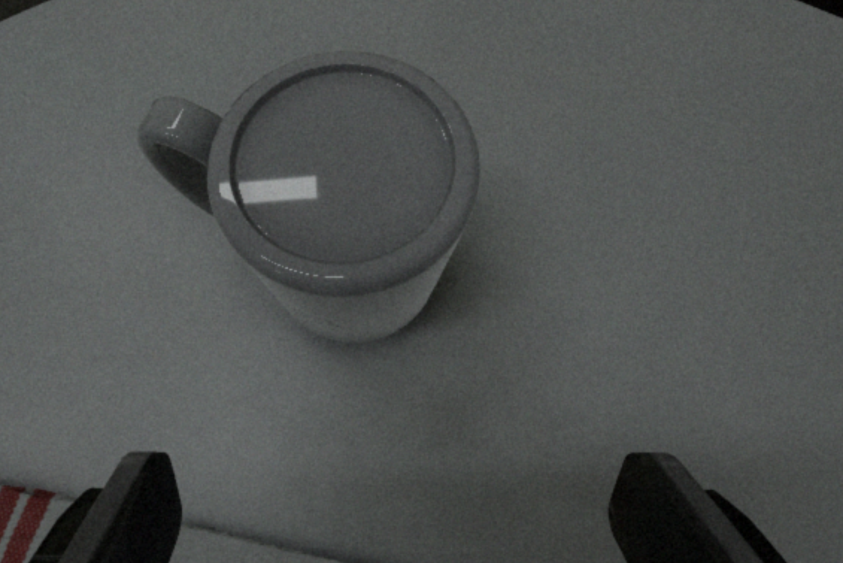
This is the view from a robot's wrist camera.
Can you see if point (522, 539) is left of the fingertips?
No

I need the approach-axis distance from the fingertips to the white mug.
2.0 in

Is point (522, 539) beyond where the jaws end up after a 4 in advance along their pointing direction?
No

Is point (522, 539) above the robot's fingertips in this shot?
No

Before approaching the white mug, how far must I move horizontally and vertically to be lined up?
Left 0.3 in, up 1.6 in

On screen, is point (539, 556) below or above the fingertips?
Below

